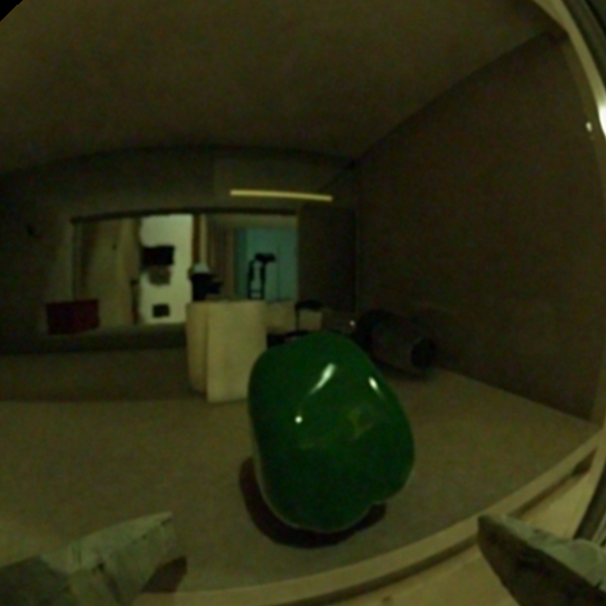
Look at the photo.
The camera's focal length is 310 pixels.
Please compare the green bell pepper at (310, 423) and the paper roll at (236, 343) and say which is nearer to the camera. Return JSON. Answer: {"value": "green bell pepper"}
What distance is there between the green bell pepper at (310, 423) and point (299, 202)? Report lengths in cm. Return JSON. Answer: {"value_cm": 59.6}
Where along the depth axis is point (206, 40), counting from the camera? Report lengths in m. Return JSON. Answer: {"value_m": 0.272}
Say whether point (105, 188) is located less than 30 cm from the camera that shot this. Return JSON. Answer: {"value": false}
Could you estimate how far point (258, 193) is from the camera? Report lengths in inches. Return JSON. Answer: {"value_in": 24.1}
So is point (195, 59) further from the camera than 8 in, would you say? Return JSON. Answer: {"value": true}
